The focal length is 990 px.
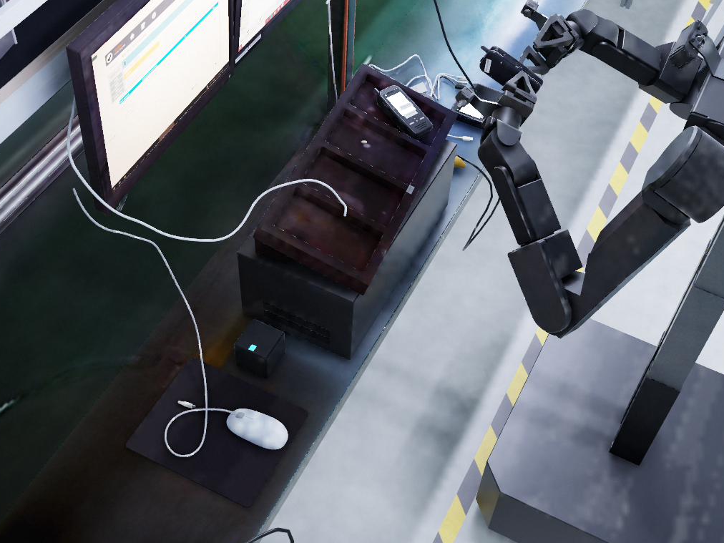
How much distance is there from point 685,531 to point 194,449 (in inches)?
49.03

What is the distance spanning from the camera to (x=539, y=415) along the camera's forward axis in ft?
8.266

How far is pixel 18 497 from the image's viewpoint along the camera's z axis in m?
1.712

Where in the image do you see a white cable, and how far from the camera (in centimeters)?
(306,179), 176.1 centimeters

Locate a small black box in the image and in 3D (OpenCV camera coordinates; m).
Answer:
[250,350], at (-0.207, 0.147, 1.831)

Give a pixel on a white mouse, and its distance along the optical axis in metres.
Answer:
[250,428], 1.773 metres

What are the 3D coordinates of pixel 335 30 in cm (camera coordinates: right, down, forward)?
(-5.8, -52.4, 215.3)

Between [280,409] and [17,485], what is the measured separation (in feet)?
1.550

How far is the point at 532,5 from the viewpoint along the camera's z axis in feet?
6.685

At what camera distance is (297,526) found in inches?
101.35

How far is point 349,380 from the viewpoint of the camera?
1.882 metres

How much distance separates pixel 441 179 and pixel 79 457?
2.870 ft

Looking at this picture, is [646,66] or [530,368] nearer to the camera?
[646,66]

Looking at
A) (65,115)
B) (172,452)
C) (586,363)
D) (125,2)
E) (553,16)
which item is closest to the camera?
(125,2)

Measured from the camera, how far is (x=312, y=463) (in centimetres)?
268.8

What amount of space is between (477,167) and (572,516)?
86.6 cm

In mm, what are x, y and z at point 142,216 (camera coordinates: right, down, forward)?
(-469, -117, 2120)

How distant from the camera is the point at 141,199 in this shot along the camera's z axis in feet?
7.052

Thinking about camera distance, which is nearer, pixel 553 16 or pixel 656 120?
pixel 553 16

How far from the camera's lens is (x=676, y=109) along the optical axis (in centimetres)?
216.7
